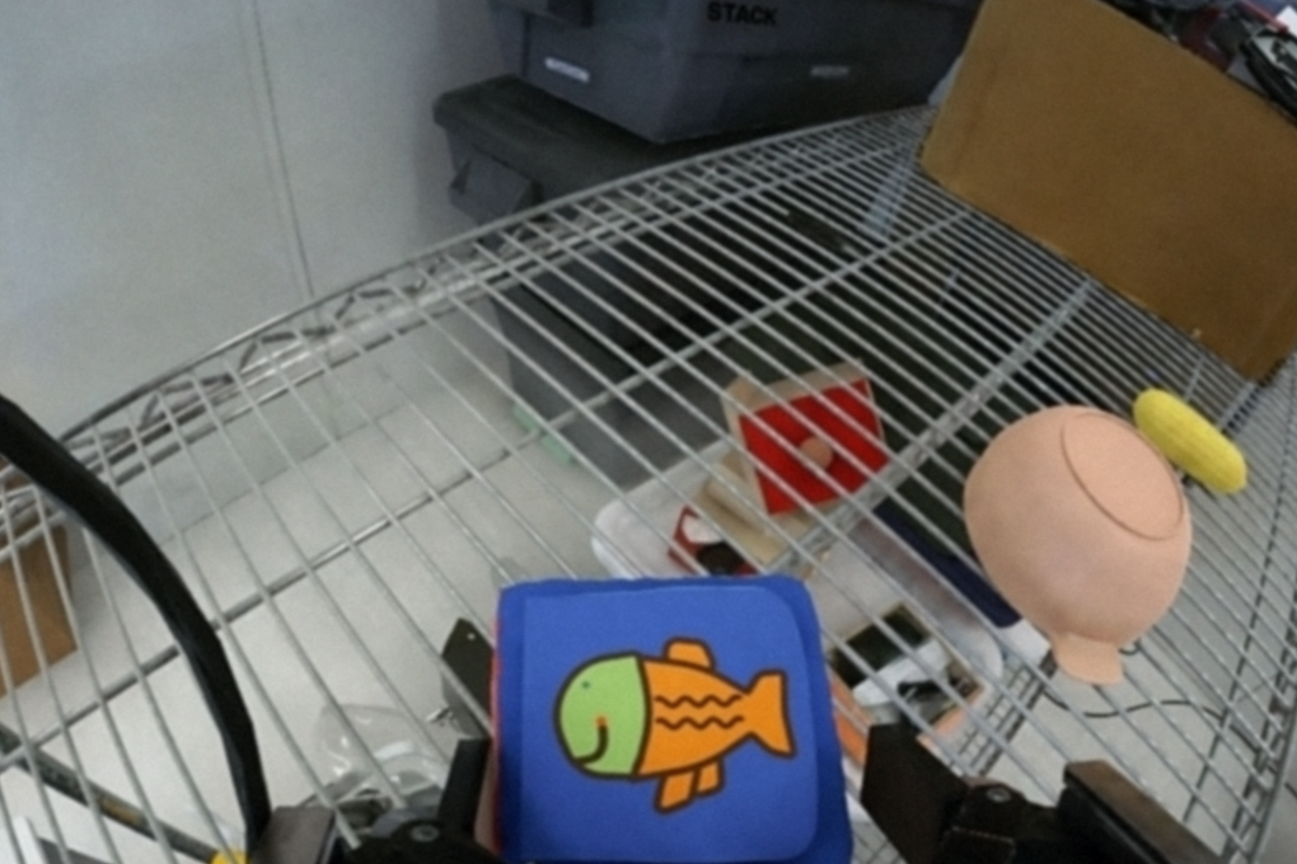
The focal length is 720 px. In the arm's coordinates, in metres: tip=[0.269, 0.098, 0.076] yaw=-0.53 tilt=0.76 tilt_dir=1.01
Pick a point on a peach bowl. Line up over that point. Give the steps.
Peach bowl: at (1078, 568)
Going straight down, the gripper lands at: (643, 810)
Offset right in the picture ≈ 0.179 m
Offset up in the picture ≈ 0.069 m
Picture right, in the arm's axes = (cos(yaw), sin(yaw)) = (cos(-0.53), sin(-0.53)) = (0.863, -0.506)
Picture up, in the arm's axes = (-sin(yaw), cos(yaw)) = (0.506, 0.863)
Move = offset right * picture right + offset up * picture up = 0.179 * (0.863, -0.506) + 0.069 * (0.506, 0.863) = (0.189, -0.031) m
Goal = tip + move = (0.269, 0.098) + (0.189, -0.031) = (0.458, 0.067) m
Length of the move = sqrt(0.189^2 + (-0.031)^2) = 0.192 m
Lined up to begin with (within 0.02 m)? 0.192 >= 0.02, so no
